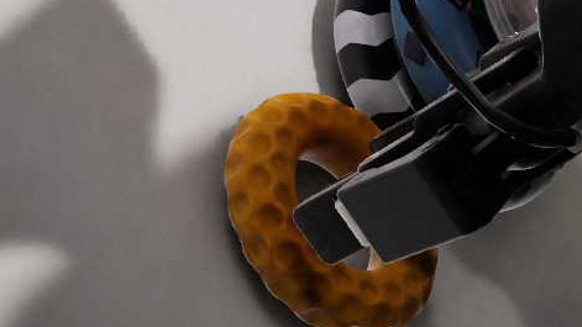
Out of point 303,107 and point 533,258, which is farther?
point 533,258

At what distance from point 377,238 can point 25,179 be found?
113 mm

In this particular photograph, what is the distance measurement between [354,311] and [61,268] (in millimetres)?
108

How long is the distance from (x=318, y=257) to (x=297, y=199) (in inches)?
0.80

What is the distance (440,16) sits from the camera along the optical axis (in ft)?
3.541

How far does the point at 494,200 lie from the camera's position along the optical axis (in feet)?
3.016

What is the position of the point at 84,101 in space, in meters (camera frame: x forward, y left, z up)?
(1.017, 0.066, 0.020)

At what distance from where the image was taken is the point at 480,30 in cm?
108.6

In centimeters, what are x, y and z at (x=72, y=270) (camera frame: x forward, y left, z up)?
(98.0, 6.7, -3.3)

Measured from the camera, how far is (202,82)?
1.060 metres

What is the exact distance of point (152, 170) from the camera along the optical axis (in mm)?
1025

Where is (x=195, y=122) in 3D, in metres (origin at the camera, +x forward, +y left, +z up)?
(1.049, 0.031, 0.013)

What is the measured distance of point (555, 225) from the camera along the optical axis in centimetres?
116.0

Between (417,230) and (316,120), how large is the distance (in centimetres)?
13.0

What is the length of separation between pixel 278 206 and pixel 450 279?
104 millimetres

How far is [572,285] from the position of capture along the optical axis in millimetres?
1151

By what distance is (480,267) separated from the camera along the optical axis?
1119 mm

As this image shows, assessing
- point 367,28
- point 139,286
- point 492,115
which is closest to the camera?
point 492,115

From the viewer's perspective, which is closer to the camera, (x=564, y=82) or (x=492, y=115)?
(x=492, y=115)

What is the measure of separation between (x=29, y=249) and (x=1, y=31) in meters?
0.077

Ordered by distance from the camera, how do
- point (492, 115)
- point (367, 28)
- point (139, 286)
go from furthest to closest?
point (367, 28) → point (139, 286) → point (492, 115)

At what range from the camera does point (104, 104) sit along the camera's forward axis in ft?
3.356

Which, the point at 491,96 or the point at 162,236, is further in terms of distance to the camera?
the point at 162,236
